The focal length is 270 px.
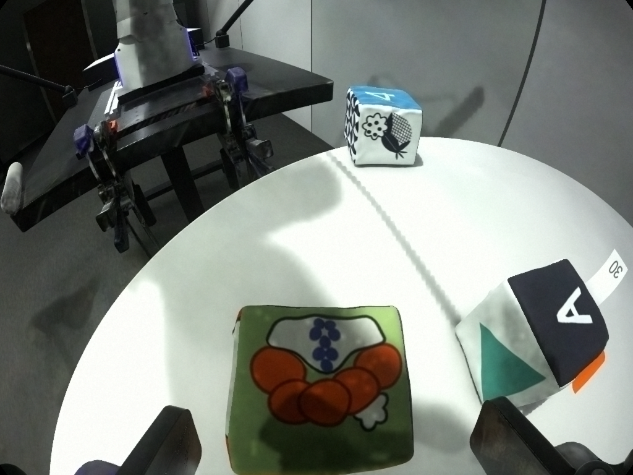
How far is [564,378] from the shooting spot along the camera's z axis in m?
0.083

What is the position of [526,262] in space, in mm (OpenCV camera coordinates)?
(230, 27, 230)

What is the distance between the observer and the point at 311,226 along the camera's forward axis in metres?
0.259

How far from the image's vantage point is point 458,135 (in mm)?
908

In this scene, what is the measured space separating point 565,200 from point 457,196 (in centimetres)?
23.9

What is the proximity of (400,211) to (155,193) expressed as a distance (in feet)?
4.556

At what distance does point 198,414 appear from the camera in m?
0.147

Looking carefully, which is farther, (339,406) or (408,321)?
(408,321)

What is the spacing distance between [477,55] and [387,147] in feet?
2.582

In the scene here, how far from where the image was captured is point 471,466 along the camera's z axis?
11.7cm

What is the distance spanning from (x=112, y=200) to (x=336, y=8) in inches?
55.04

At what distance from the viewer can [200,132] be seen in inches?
14.09

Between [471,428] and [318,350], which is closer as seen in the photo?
[318,350]

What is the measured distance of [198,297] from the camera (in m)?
0.207

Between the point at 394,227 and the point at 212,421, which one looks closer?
the point at 212,421

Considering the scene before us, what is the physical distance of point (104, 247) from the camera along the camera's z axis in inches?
45.63

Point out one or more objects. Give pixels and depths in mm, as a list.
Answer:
- square plush toy [325, 407]: 91 mm

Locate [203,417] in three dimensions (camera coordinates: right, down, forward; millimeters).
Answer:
(-79, 124, 146)
